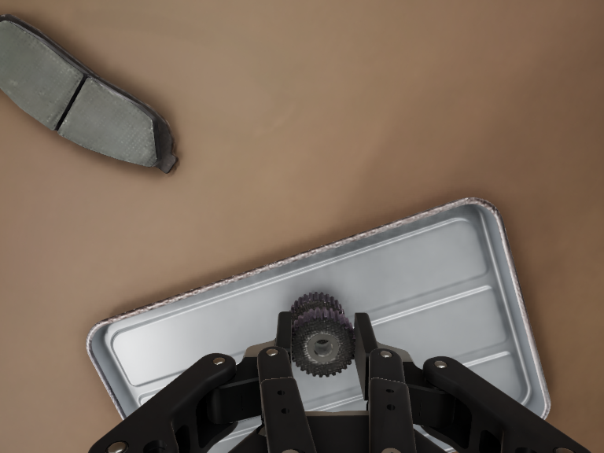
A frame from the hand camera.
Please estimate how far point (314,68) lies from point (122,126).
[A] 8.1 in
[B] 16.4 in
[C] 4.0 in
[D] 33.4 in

[C] 4.0 in

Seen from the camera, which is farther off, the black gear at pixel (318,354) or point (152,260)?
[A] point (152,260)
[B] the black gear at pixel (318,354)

[A] point (152,260)

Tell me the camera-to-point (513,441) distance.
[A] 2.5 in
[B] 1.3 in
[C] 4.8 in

[C] 4.8 in

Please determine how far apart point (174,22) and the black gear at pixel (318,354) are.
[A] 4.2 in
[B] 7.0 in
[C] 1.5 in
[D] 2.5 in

[B] 7.0 in

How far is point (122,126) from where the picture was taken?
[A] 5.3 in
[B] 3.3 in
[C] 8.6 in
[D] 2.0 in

[C] 8.6 in

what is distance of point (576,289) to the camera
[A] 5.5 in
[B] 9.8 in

[B] 9.8 in

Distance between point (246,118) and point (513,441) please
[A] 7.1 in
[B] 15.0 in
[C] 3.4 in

[A] 7.1 in

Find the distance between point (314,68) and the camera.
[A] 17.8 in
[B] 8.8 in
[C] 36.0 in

[B] 8.8 in

